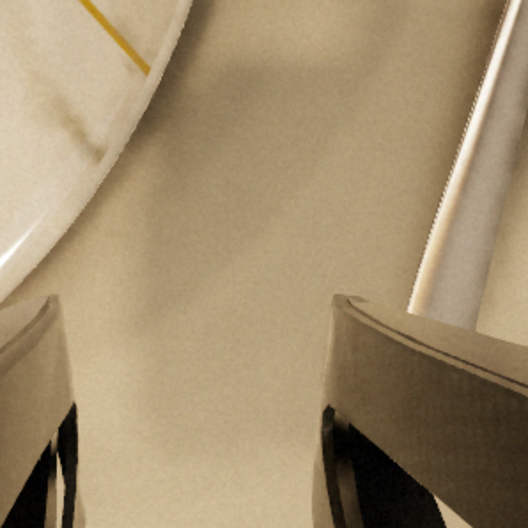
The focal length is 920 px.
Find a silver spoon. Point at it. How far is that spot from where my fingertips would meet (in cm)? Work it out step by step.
Where the fingertips would meet: at (189, 357), depth ≈ 9.2 cm
Silver spoon: at (509, 69), depth ≈ 16.6 cm
Forward = object depth - fingertip depth = 16.6 - 9.2 = 7.4 cm
Right of the fingertips ≈ 6.2 cm
Down from the fingertips ≈ -4.6 cm
Distance = sqrt(forward^2 + right^2 + down^2) = sqrt(7.4^2 + 6.2^2 + (-4.6)^2) = 10.7 cm
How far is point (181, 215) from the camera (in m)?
0.17
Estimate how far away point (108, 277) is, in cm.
17.7
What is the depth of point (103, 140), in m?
0.15
